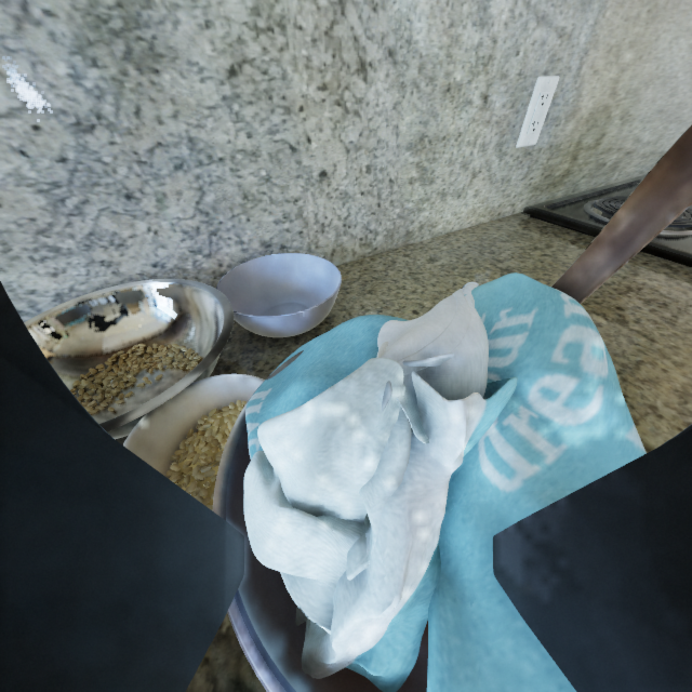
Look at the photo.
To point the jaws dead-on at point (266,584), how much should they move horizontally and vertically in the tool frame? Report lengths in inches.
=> The sideways and vertical offset from the gripper's axis to point (266,584) is 1.8 inches to the left and 2.2 inches down.
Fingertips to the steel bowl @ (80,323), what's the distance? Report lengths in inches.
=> Distance from the claw tips to the steel bowl @ (80,323) is estimated at 17.3 inches.
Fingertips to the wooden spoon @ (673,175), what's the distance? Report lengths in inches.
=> Distance from the claw tips to the wooden spoon @ (673,175) is estimated at 8.6 inches.
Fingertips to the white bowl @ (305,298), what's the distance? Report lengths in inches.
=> Distance from the claw tips to the white bowl @ (305,298) is estimated at 15.9 inches.
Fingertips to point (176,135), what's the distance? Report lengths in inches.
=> Distance from the claw tips to point (176,135) is estimated at 17.6 inches.
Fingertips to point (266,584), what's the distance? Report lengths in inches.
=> Distance from the claw tips to point (266,584) is estimated at 3.7 inches.
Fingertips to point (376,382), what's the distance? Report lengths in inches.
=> Distance from the claw tips to point (376,382) is estimated at 2.1 inches.
